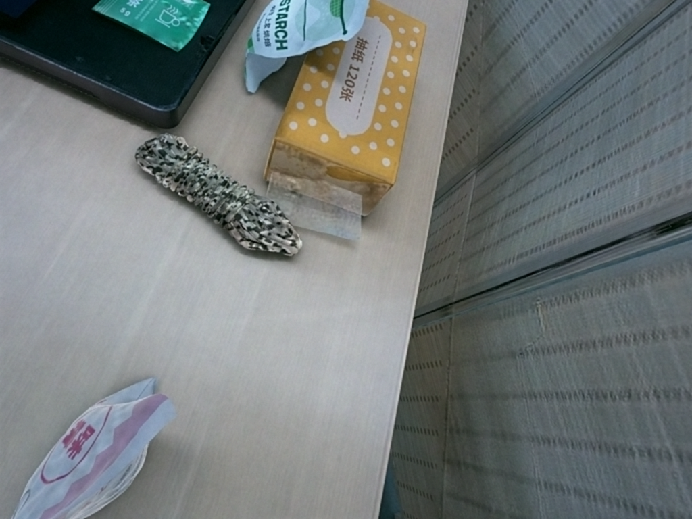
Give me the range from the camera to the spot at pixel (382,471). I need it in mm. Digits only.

374

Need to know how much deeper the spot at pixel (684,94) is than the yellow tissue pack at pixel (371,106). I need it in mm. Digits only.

78

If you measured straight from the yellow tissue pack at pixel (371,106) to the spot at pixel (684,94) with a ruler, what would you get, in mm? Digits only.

419

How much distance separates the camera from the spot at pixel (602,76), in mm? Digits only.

716

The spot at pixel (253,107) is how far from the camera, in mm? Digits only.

465

